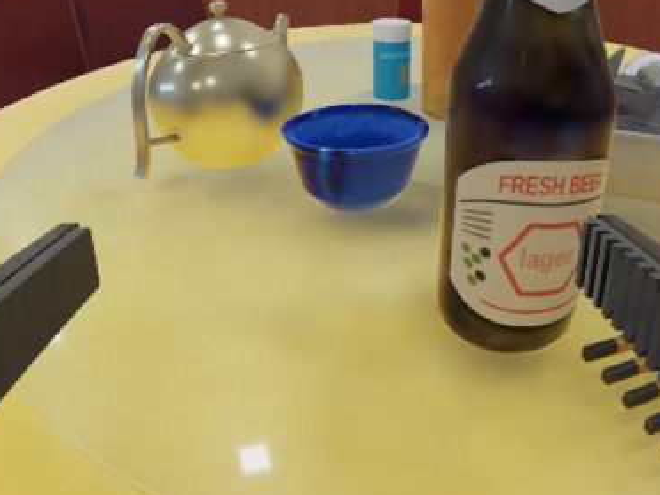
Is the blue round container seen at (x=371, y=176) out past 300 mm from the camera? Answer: yes
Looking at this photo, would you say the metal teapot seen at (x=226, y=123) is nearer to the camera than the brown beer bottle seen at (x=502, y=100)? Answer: no
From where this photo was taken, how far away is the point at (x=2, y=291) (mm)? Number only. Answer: 68
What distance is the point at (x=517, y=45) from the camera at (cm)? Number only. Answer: 19.6
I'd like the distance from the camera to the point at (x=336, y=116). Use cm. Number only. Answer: 42.9
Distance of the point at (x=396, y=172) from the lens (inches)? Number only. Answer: 14.5
